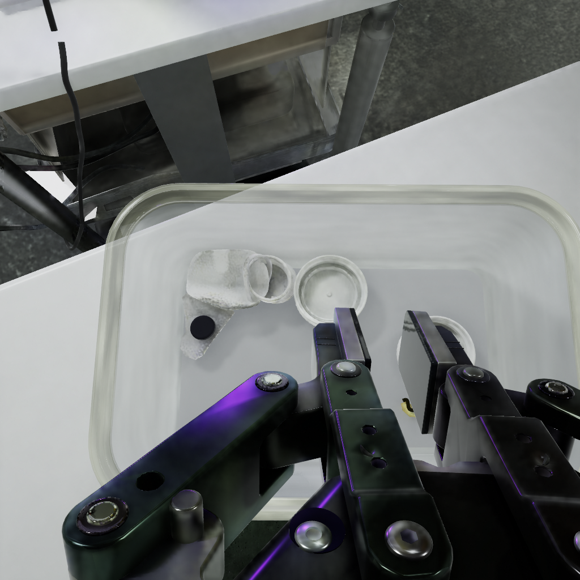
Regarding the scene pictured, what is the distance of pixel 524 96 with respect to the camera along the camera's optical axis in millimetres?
257

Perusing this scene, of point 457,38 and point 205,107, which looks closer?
point 205,107

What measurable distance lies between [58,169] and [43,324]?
665 mm

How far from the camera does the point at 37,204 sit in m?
0.619

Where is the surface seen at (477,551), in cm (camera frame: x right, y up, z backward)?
(2.8, -3.9, -7.7)

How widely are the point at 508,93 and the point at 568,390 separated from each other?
0.192 m

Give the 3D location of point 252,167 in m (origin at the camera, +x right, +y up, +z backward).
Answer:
(-0.074, 0.242, -1.016)

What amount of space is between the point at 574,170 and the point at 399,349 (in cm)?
12.6

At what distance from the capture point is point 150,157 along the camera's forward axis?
1.008 metres

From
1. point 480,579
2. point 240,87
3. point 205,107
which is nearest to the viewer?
point 480,579

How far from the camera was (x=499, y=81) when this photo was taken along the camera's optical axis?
1267 millimetres

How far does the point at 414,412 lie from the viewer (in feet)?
0.483

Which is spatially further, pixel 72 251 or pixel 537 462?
pixel 72 251

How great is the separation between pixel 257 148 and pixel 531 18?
0.840m

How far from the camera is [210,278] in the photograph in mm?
229

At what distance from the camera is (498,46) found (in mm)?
1288

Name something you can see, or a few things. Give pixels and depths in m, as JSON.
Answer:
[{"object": "black stopper", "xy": [197, 329], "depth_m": 0.222}]

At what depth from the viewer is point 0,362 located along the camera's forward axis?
23.0 cm
